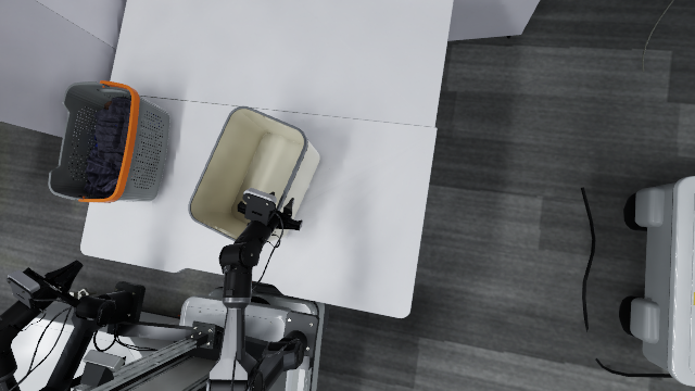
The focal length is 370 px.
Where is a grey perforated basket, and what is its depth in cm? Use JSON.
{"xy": [87, 95], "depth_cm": 121.5}
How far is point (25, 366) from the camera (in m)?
1.595
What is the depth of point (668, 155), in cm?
167.6
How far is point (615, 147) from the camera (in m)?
1.719
